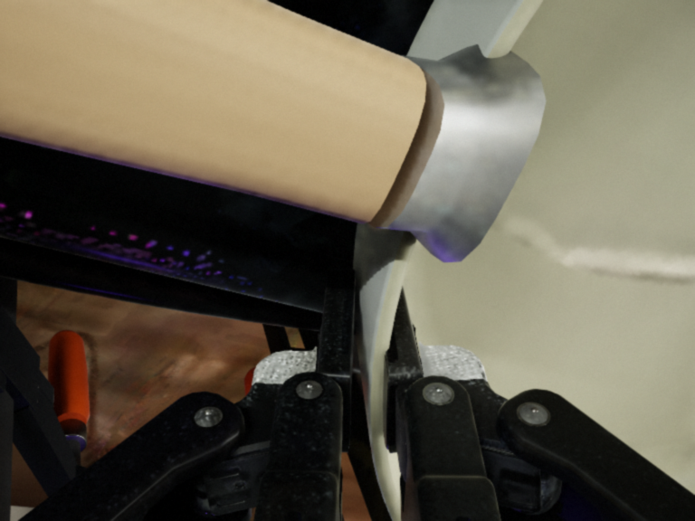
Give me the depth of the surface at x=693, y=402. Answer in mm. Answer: Approximately 279 millimetres.
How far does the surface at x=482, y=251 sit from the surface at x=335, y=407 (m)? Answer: Approximately 0.092 metres.
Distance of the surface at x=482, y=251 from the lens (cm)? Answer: Approximately 21.1 centimetres.
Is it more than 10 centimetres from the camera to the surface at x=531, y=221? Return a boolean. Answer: True
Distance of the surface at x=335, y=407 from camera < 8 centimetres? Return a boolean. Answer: False
